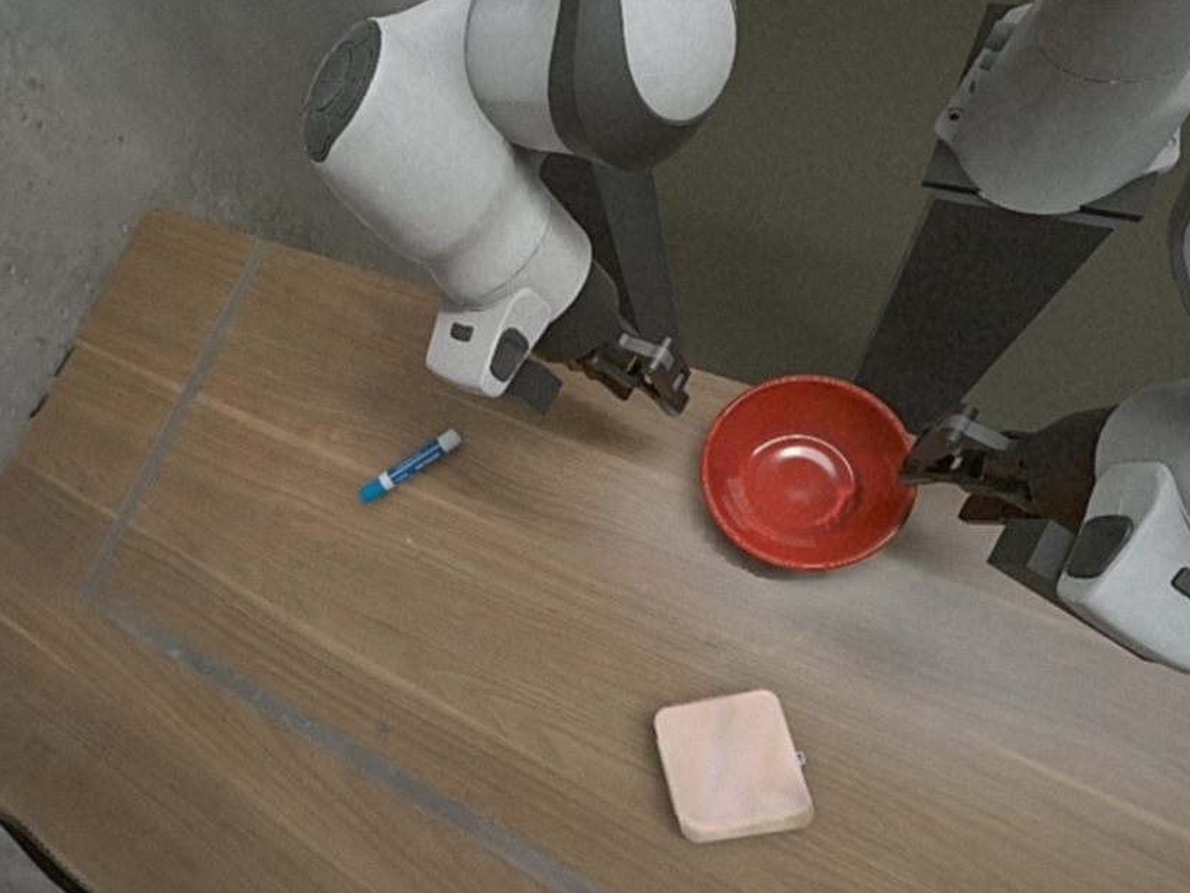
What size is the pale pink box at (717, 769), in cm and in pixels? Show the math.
Real size ≈ 10.7 cm
Edges: (666, 779), (802, 753)
Size in pixels = √((802 − 666)² + (779 − 753)²) = 138 px
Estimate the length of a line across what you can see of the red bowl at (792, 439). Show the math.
Real size ≈ 16.4 cm
Edges: (808, 375), (808, 570)
Size in pixels = 570 − 375 = 195 px
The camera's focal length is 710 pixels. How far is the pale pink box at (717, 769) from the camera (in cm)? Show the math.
Depth = focal length × real size / size in pixels = 710 × 10.7 / 138 = 55.1 cm
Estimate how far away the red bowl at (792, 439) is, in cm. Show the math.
Depth = focal length × real size / size in pixels = 710 × 16.4 / 195 = 59.7 cm
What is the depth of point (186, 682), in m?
0.766
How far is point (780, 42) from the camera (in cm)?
174.5
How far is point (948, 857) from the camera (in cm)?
52.7
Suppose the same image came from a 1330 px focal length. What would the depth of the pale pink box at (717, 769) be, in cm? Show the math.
Depth = focal length × real size / size in pixels = 1330 × 10.7 / 138 = 103.1 cm
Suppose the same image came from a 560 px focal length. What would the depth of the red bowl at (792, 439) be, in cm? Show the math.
Depth = focal length × real size / size in pixels = 560 × 16.4 / 195 = 47.1 cm
